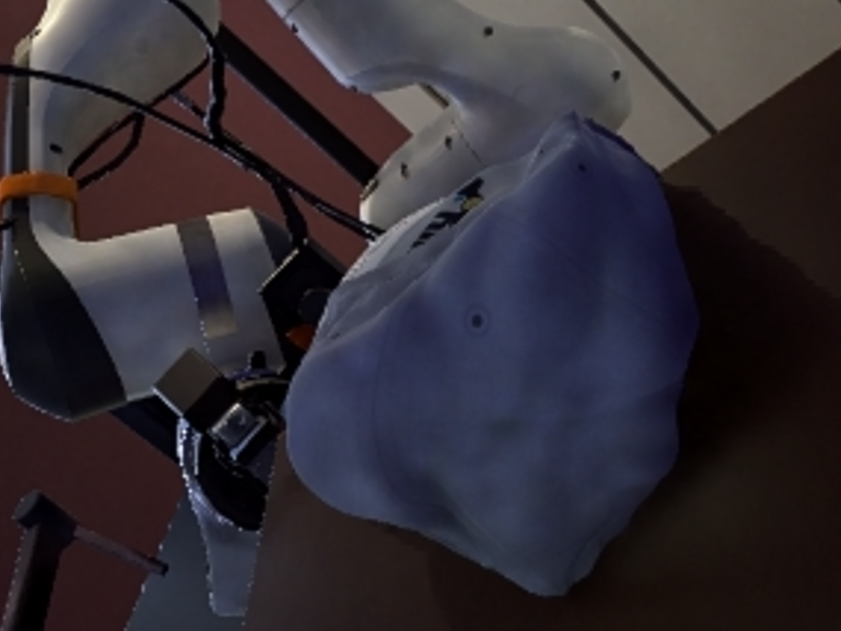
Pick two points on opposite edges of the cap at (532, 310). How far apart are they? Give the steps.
Real size ≈ 13.4 cm
Edge pixels: (430, 539), (612, 132)
Apparent size = √((612 − 430)² + (539 − 132)²) = 446 px
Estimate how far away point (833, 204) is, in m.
0.48
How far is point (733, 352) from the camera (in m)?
0.46
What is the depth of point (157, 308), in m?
0.91
